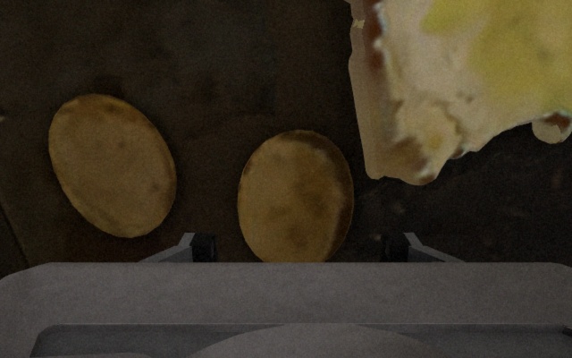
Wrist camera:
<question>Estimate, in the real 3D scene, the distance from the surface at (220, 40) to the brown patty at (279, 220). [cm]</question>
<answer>I'd say 11.0 cm.</answer>
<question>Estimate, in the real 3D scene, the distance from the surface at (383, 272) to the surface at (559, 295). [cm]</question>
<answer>I'd say 5.2 cm.</answer>
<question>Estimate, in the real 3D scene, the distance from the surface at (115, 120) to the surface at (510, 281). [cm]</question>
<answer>I'd say 21.1 cm.</answer>
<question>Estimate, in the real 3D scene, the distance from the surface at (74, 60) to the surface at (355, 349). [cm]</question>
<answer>I'd say 24.0 cm.</answer>
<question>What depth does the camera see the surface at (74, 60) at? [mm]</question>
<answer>About 249 mm from the camera.</answer>
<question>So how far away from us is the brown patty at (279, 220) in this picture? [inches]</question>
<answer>Roughly 10.5 in from the viewpoint.</answer>
